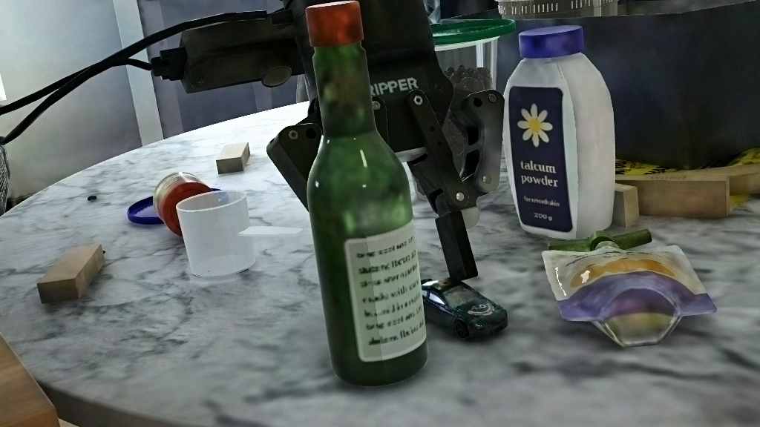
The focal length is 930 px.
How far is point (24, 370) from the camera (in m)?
0.381
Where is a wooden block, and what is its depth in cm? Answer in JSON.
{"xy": [236, 156], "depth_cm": 91.9}
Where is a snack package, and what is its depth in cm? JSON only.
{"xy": [615, 298], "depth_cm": 44.5}
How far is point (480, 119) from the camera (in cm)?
51.8
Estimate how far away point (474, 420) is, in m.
0.398
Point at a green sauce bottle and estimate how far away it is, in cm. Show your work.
Position in the image: (367, 273)
Edges: (339, 45), (383, 385)
Apparent size = √((383 - 339)² + (385 - 45)²) = 343 px
Physical size ≈ 15.7 cm
Distance from the camera = focal length × physical size / apparent size = 930 × 15.7 / 343 = 42.6 cm
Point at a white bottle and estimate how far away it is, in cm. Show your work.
Position in the image: (580, 188)
Edges: (504, 150), (615, 143)
Apparent size = √((615 - 504)² + (150 - 143)²) = 111 px
Physical size ≈ 7.2 cm
Distance from the camera = focal length × physical size / apparent size = 930 × 7.2 / 111 = 60.3 cm
